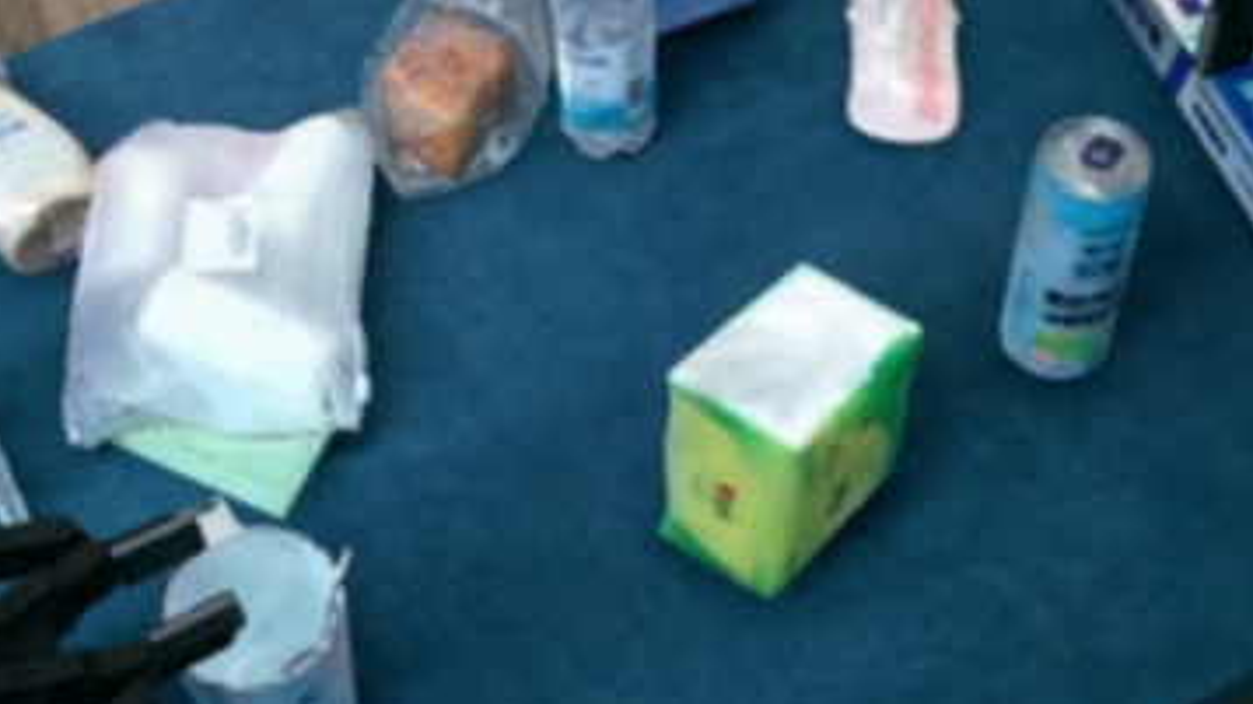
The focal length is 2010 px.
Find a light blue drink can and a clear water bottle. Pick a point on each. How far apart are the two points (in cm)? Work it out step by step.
Light blue drink can: pixel (1051, 313), depth ≈ 100.9 cm
Clear water bottle: pixel (600, 33), depth ≈ 108.6 cm
Offset across the image ≈ 26.8 cm
Depth offset = 108.6 - 100.9 = 7.7 cm
Distance = sqrt(offset across the image^2 + depth offset^2) = sqrt(26.8^2 + 7.7^2) = 27.9 cm
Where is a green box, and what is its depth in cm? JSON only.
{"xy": [764, 425], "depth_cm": 89.0}
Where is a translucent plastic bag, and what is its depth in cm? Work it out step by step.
Pixel: (271, 288)
Edges: (77, 274), (360, 282)
Apparent size = sqrt((360 - 77)^2 + (282 - 274)^2) = 283 px
Physical size ≈ 15.0 cm
Depth = focal length * physical size / apparent size = 2010 * 15.0 / 283 = 106.5 cm
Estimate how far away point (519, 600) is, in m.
0.985
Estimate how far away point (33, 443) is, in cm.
106.5
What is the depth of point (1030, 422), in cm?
103.6
